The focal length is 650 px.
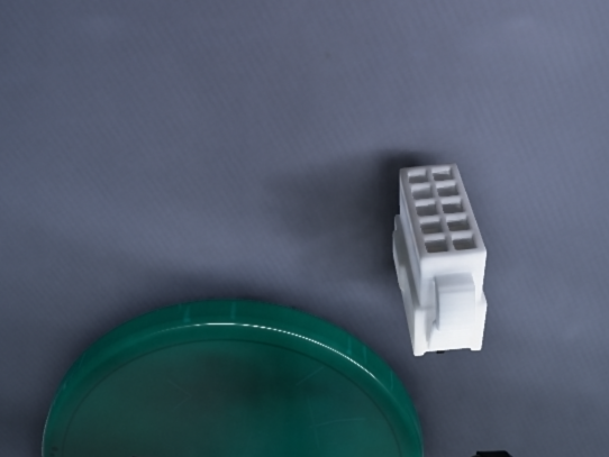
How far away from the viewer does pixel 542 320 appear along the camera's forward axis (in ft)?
0.45

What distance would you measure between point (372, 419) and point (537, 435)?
42 millimetres

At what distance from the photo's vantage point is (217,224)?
12.8 centimetres

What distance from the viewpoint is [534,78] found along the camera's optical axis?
4.58 inches

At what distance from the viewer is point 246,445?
0.473 feet

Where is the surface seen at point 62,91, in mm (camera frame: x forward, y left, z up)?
(117, 44, 25)

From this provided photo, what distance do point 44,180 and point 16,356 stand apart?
0.142 feet

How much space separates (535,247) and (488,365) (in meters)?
0.03

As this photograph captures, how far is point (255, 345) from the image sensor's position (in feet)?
0.43

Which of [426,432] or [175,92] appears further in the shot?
[426,432]

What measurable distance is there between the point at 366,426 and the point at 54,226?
0.255ft

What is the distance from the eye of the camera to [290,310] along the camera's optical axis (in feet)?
0.44

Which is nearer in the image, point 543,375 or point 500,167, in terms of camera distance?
point 500,167

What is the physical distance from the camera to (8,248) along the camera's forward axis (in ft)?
0.43

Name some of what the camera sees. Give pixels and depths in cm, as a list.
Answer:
- white connector [434,263]: 9.9 cm

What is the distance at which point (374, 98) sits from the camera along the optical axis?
11.8 centimetres

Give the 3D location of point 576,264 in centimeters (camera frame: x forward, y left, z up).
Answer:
(13.2, -5.5, -0.7)
